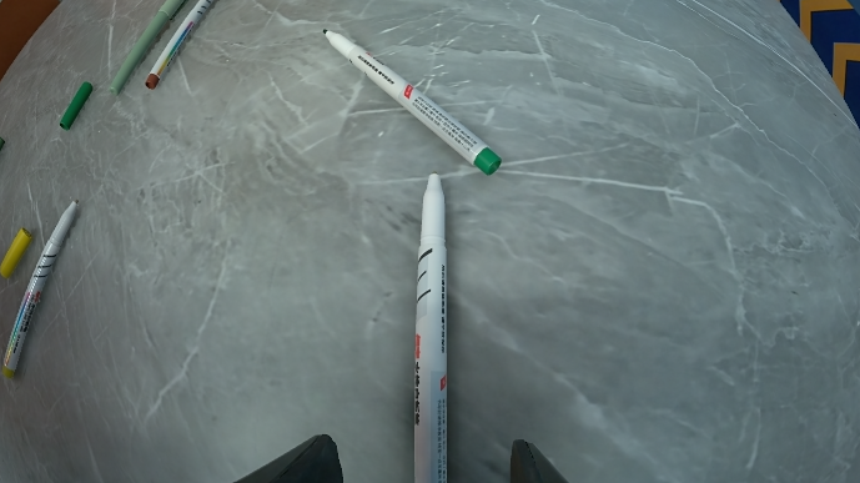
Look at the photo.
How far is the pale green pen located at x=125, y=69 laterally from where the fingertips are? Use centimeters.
left 24.0

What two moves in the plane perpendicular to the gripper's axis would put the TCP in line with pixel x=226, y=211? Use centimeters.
left 9.6, up 4.8

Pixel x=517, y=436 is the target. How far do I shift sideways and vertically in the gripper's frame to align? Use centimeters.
right 2.8, down 2.0

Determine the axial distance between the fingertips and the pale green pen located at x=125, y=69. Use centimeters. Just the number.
13.6

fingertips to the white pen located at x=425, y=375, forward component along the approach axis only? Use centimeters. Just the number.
3.7

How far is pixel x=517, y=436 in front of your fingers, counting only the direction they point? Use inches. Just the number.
1.3

